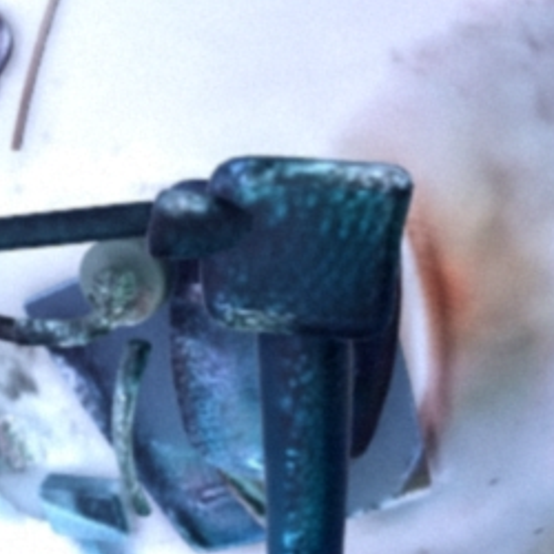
- greater camera distance (the spot at pixel (14, 85), the dark cord near (12, 231)): the spot at pixel (14, 85)
- range to the spot at pixel (364, 187): 10.9 cm
- the spot at pixel (552, 198) distance from viewpoint: 23.5 cm
- the spot at pixel (264, 5) observed depth: 21.9 cm
